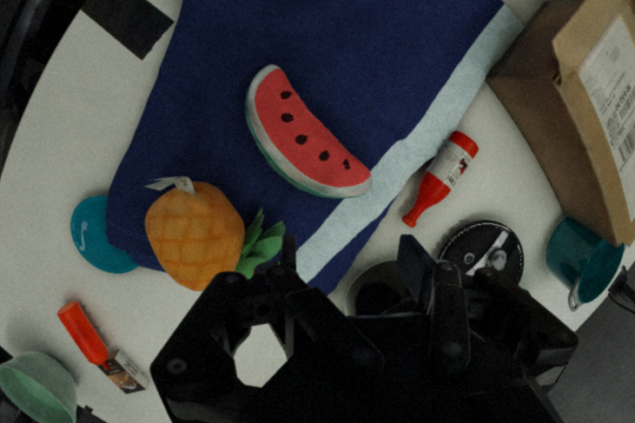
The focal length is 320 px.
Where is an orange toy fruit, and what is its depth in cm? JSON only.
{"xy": [207, 228], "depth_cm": 23.9}
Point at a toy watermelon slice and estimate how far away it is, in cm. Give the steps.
Position in the image: (307, 168)
Edge pixels: (271, 167), (322, 124)
Apparent span = sqrt((322 - 271)**2 + (167 - 124)**2) = 67 px
Real span ~ 5.4 cm
Depth = focal length * real span / apparent span = 320 * 5.4 / 67 = 25.8 cm
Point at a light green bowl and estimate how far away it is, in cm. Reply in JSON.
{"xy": [18, 375], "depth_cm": 38.4}
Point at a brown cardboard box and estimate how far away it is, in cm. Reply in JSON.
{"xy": [597, 90], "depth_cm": 16.0}
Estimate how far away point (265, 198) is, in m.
0.31
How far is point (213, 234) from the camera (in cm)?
24.2
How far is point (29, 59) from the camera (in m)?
0.83
